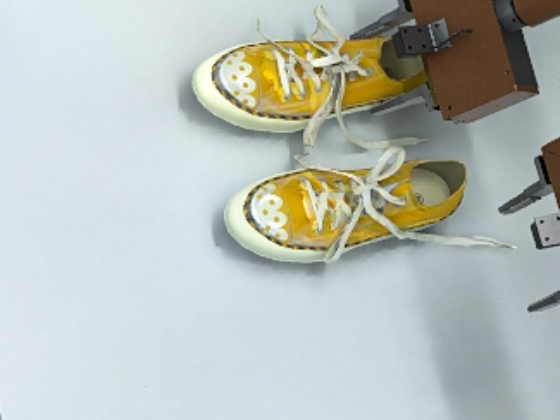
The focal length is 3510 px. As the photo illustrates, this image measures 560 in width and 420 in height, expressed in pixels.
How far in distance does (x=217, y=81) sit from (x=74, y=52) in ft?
0.442

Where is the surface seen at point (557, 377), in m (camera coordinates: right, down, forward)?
(0.264, 0.160, 3.338)

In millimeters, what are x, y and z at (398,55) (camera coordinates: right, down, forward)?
(110, -143, 3251)

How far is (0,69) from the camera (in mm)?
3193

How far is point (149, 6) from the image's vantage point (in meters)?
3.282

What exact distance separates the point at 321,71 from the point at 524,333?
32.1cm

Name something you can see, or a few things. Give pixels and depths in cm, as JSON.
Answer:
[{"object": "yellow sneaker", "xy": [264, 224], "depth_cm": 319.9}]

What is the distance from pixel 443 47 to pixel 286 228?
226mm

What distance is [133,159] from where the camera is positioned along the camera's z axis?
322.1 cm

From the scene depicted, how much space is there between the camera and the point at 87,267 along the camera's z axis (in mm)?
3163

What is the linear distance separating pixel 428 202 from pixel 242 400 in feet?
0.932

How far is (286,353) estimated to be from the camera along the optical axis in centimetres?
322.1

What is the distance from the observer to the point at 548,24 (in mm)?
3470

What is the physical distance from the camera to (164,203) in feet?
10.560

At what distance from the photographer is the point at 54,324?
3.131m
